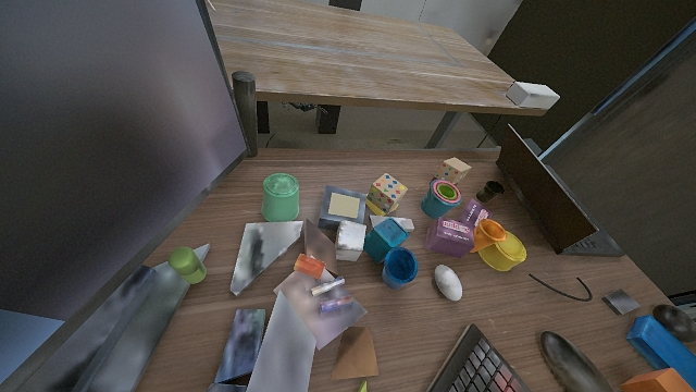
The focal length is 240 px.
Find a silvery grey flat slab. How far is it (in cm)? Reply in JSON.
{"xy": [272, 243], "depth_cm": 45.5}
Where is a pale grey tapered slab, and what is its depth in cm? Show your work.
Pixel: (278, 355)
Edge pixels: (263, 340), (313, 357)
Span in pixels = sqrt((313 - 263)^2 + (357 - 340)^2) = 53 px
Real span ≈ 6.4 cm
Distance from the camera = focal length * real span / span in pixels = 240 * 6.4 / 53 = 29.0 cm
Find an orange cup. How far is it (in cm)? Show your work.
Pixel: (481, 235)
Edge pixels: (479, 220), (489, 244)
Span in pixels = sqrt((489 - 479)^2 + (244 - 220)^2) = 26 px
Real span ≈ 5.6 cm
Distance from the camera = focal length * real span / span in pixels = 240 * 5.6 / 26 = 51.7 cm
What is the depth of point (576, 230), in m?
0.499
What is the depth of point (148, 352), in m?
0.322
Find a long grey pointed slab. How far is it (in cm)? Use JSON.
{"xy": [136, 359], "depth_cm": 31.5}
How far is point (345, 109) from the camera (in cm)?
213.7
